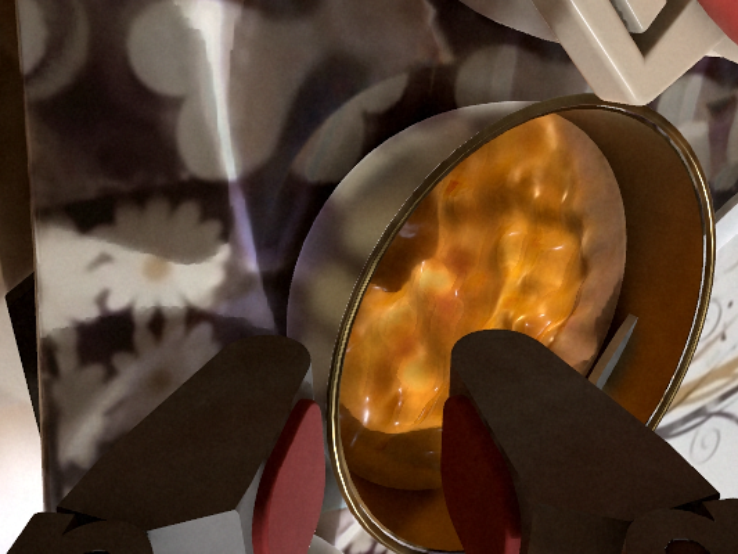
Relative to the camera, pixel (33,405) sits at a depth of 45.5 cm.
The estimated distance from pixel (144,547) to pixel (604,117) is 13.9 cm.
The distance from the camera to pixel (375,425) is 17.8 cm.
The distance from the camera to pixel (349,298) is 13.6 cm.
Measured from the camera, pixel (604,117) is 17.0 cm away.
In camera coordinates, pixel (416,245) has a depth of 16.9 cm.
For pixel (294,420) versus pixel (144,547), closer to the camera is pixel (144,547).
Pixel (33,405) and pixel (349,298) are 39.4 cm apart.
